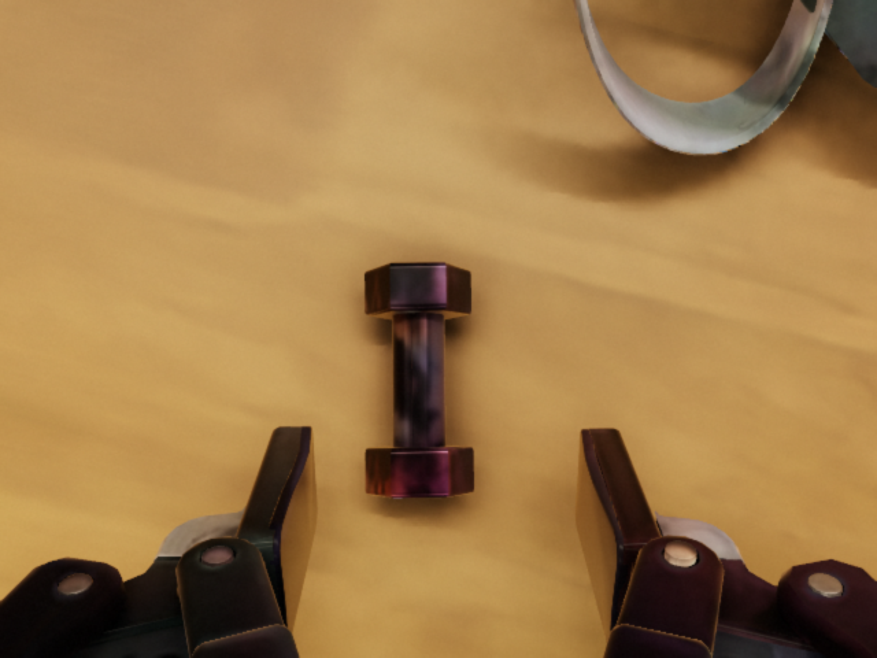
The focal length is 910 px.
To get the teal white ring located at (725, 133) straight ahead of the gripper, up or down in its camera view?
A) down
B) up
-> B
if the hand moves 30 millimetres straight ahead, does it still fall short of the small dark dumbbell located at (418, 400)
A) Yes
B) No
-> B
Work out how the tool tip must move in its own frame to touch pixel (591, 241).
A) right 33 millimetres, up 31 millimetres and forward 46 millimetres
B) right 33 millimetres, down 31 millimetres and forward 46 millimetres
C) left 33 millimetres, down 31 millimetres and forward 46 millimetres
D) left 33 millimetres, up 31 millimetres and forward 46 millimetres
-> A
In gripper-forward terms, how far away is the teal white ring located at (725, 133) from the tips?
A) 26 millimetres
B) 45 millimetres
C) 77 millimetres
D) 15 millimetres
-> B
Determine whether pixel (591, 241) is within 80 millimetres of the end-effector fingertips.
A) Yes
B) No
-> A
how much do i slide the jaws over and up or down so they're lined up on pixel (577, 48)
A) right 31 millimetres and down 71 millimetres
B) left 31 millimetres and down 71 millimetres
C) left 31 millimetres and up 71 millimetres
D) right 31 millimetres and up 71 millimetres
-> D
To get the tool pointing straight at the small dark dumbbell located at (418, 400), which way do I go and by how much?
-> Left 6 millimetres and up 7 millimetres.
